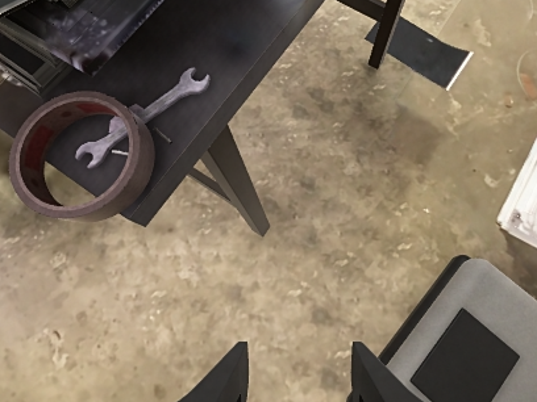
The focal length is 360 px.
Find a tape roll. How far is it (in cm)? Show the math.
Pixel: (24, 181)
Opposite edges: (31, 209), (130, 110)
Apparent span = sqrt((130 - 31)**2 + (209 - 110)**2) = 140 px
True span ~ 9.4 cm
Depth = focal length * true span / apparent span = 360 * 9.4 / 140 = 24.2 cm
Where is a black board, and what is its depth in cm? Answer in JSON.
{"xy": [408, 40], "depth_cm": 125.5}
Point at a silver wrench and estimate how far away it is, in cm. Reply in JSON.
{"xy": [195, 87], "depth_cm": 29.4}
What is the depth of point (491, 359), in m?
0.77
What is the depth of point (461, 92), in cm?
119.3
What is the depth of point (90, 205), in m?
0.24
